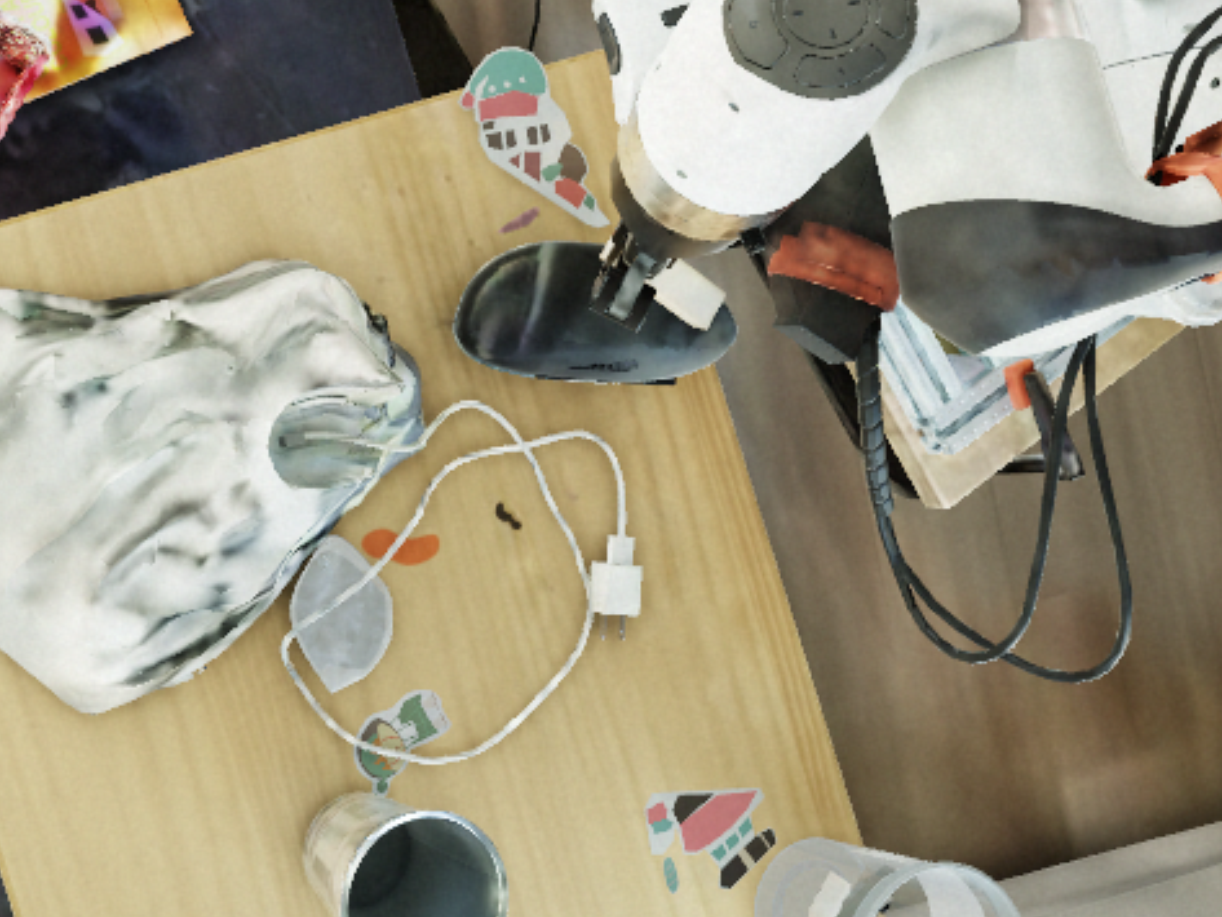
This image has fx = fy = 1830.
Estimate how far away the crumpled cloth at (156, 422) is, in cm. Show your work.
True span ≈ 20.1 cm
Edge pixels: (95, 299), (255, 619)
Span in pixels = √((255 - 95)² + (619 - 299)²) = 358 px
Distance = focal length · true span / span in pixels = 1830 · 20.1 / 358 = 102.7 cm
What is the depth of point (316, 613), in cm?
101.2
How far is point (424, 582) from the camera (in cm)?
108.7
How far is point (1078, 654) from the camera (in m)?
2.35
